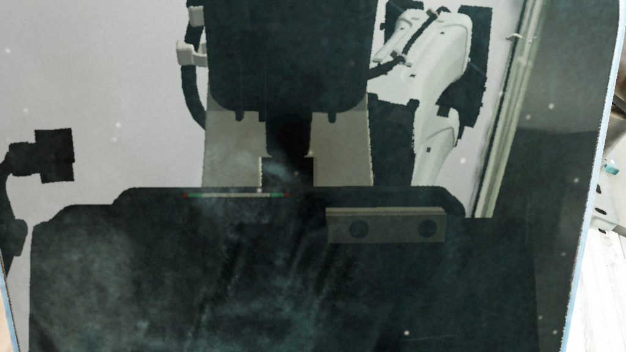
Depth to pixel (x=477, y=249), please.
Answer: 6.3 cm
Guess how far pixel (x=64, y=311) is from the lens.
Answer: 6.3 cm
Give me the depth of pixel (x=42, y=338).
Answer: 6.5 cm
Depth reading at pixel (x=343, y=337)?
Answer: 6.6 cm
